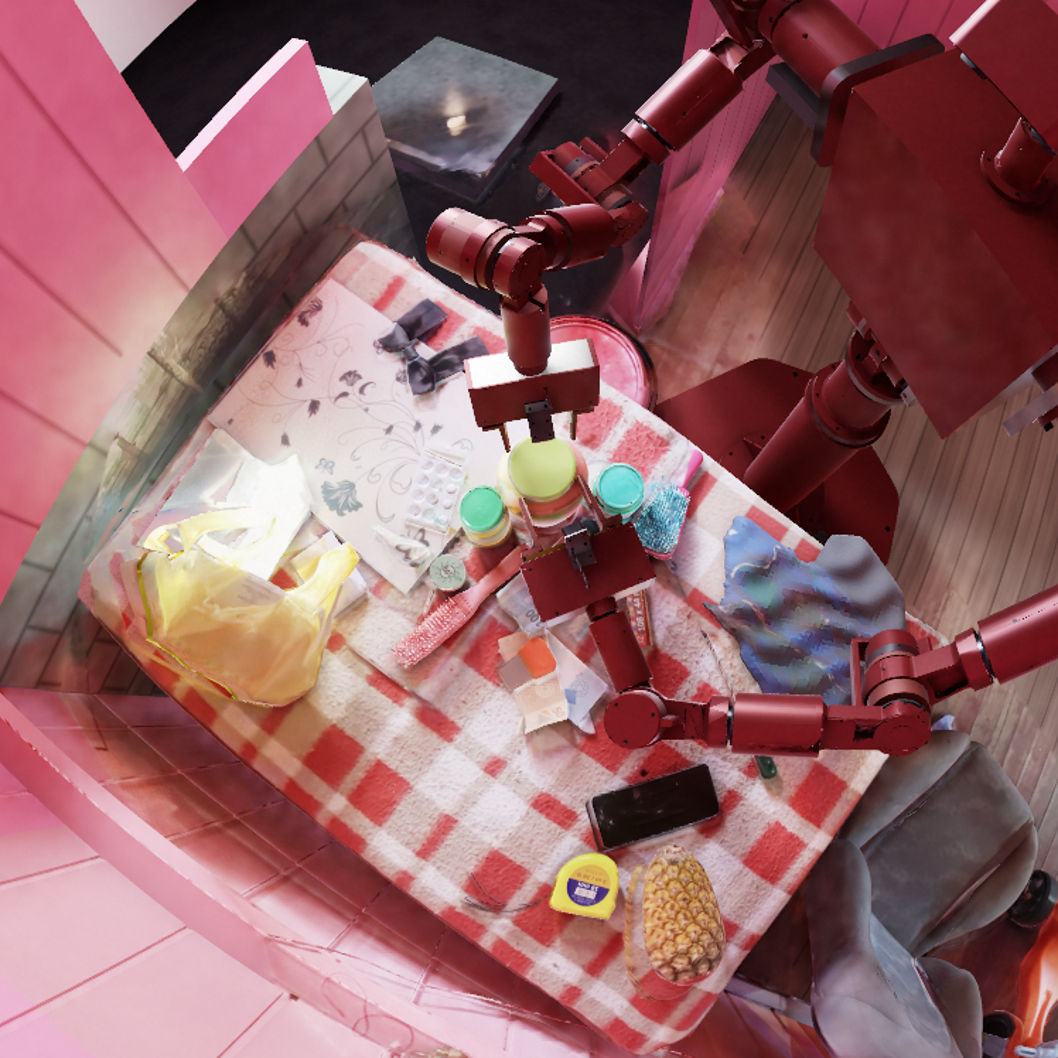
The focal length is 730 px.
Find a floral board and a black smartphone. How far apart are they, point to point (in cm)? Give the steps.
Floral board: pixel (333, 351), depth ≈ 107.3 cm
Black smartphone: pixel (685, 802), depth ≈ 91.1 cm
Difference in the image plane ≈ 81.2 cm
Depth difference = 107.3 − 91.1 = 16.2 cm
Total distance = √(difference in the image plane² + depth difference²) = √(81.2² + 16.2²) = 82.8 cm
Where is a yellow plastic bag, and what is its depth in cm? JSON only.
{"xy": [183, 594], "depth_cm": 90.7}
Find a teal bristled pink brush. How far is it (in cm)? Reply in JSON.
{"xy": [661, 543], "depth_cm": 95.4}
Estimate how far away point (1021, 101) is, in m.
0.325
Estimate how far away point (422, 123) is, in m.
2.007
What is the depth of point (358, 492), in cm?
102.3
